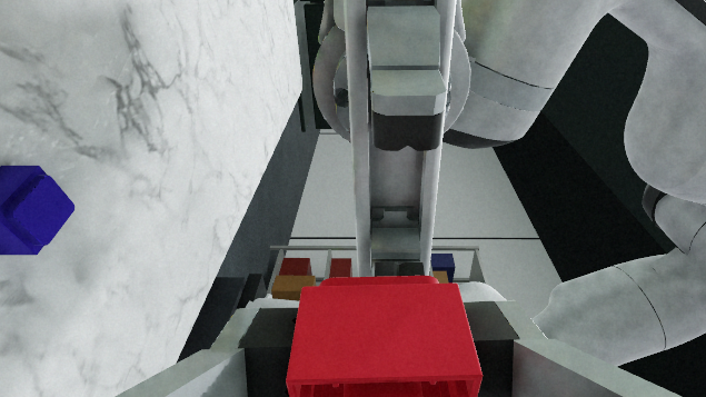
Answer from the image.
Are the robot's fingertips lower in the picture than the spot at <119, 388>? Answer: no
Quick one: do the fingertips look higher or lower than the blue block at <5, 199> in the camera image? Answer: lower
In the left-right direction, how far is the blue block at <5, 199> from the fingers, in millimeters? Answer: 167 millimeters left
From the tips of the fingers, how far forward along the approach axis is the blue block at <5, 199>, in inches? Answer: 3.5 inches
